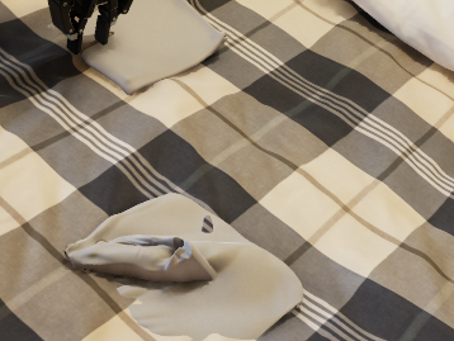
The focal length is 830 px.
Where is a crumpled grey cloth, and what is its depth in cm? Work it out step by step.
Pixel: (217, 287)
Edges: (105, 220), (265, 330)
Apparent size = sqrt((265 - 105)**2 + (330 - 220)**2) = 194 px
Real size ~ 21.0 cm
Depth = focal length * real size / apparent size = 830 * 21.0 / 194 = 89.8 cm
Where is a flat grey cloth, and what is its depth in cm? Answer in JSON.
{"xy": [181, 42], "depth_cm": 118.5}
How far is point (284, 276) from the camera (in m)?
0.891
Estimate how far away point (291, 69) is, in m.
1.229
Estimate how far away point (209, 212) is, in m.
0.955
